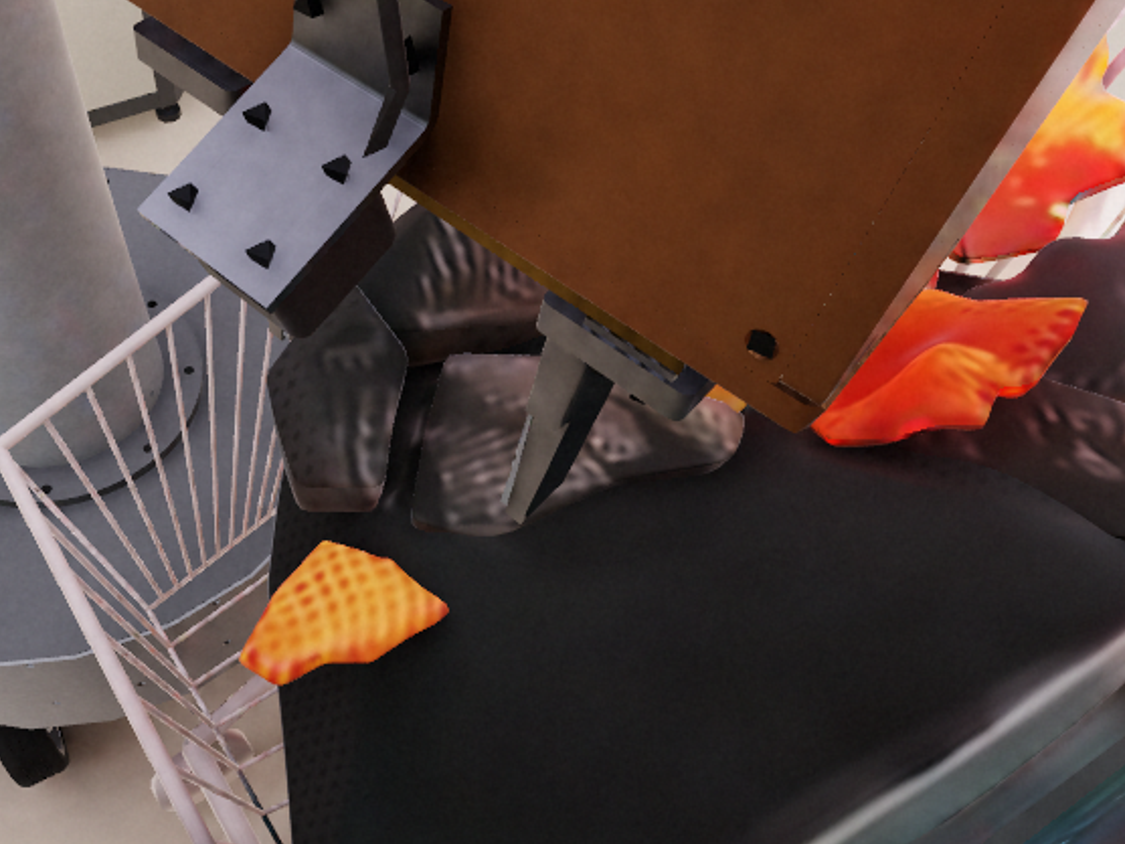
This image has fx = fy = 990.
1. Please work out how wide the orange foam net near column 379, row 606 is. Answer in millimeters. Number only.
60
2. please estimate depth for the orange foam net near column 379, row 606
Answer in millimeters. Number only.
377
